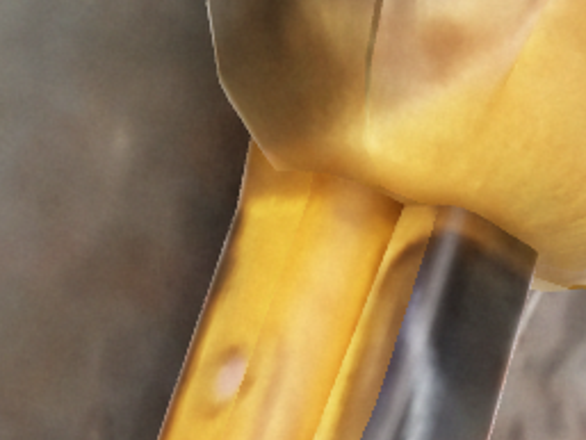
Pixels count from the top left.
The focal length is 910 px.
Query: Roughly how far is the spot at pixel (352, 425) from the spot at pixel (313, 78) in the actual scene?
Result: 4.7 cm.
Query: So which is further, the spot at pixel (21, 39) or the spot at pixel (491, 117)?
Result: The spot at pixel (21, 39).
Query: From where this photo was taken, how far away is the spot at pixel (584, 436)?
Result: 23.3 cm.
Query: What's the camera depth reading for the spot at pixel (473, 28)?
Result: 11.1 cm.
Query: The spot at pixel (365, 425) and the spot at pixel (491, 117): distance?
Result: 4.3 cm.
